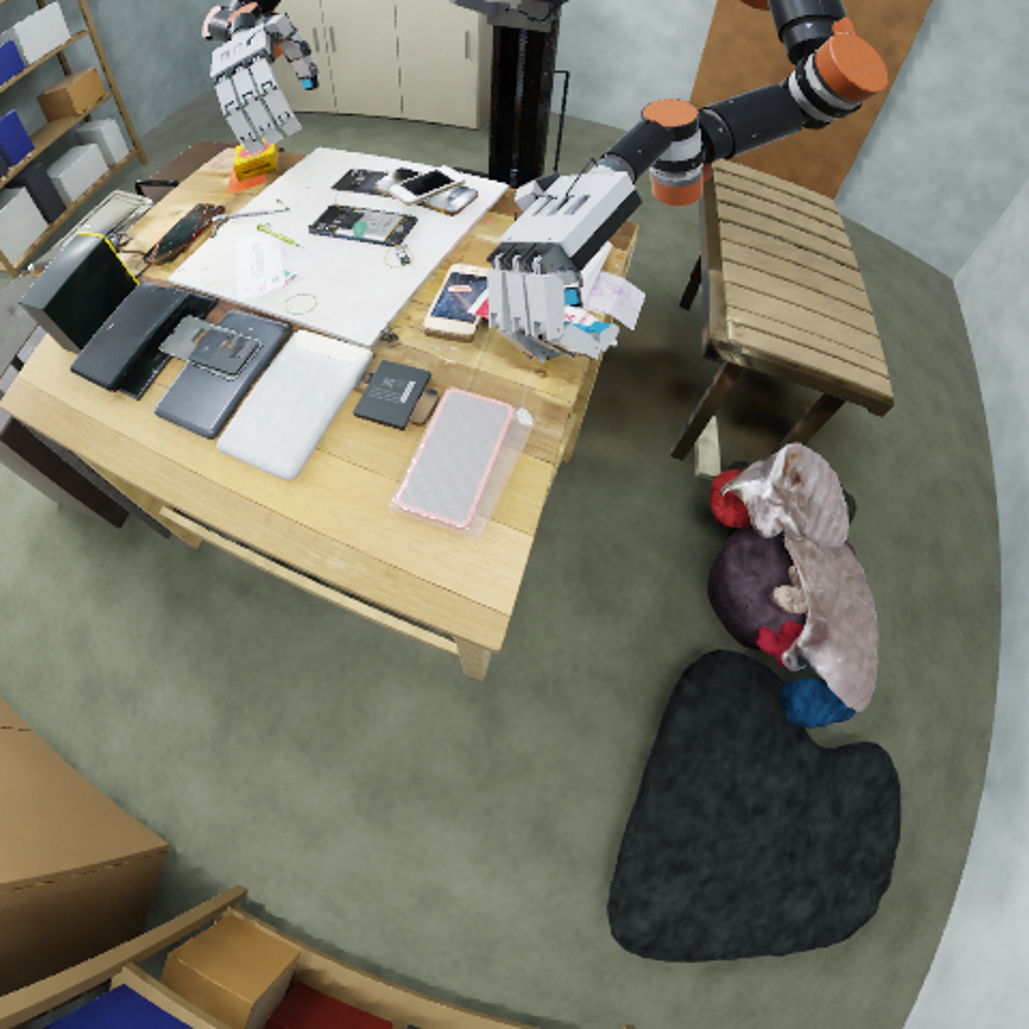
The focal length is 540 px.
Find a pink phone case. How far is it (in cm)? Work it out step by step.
Pixel: (479, 446)
Edges: (420, 442), (505, 482)
Apparent span = √((505 − 420)² + (482 − 442)²) = 94 px
Actual span ≈ 10.3 cm
Distance from the camera = focal length × actual span / apparent span = 540 × 10.3 / 94 = 59.2 cm
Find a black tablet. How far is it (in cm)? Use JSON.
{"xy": [108, 352], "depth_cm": 59.4}
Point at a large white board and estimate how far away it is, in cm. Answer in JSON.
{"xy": [348, 307], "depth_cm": 64.8}
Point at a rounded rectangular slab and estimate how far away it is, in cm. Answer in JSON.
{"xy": [206, 408], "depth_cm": 58.1}
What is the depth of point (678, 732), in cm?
103.2
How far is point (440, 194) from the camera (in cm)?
73.8
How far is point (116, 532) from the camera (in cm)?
129.0
